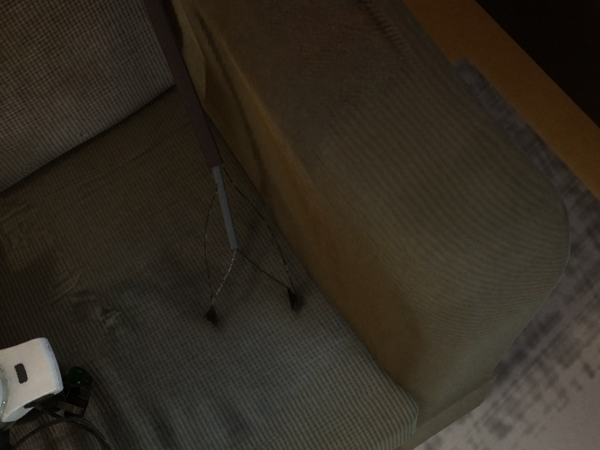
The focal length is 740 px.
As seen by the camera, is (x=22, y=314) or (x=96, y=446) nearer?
(x=96, y=446)

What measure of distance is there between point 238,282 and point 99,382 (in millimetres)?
237

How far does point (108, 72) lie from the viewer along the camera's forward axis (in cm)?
111.0

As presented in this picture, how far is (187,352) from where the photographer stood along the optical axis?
103.5cm

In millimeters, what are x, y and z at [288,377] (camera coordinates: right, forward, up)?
(-16, 995, -204)

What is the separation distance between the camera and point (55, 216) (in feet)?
3.786

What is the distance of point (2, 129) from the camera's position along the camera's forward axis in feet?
3.445

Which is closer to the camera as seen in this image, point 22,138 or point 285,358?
point 285,358

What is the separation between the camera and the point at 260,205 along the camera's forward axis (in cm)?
112.3

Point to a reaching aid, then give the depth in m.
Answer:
(160, 28), 0.952 m

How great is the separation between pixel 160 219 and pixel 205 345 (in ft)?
0.711

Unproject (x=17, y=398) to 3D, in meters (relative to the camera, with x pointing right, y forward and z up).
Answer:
(-0.301, 0.791, -0.185)

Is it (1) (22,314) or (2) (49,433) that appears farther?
(1) (22,314)

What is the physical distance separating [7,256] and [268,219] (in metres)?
0.406

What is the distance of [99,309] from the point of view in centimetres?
107.7

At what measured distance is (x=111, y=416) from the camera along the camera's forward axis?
1.006m

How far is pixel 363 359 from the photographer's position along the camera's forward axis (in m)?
0.987

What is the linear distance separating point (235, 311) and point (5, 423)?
0.353 meters
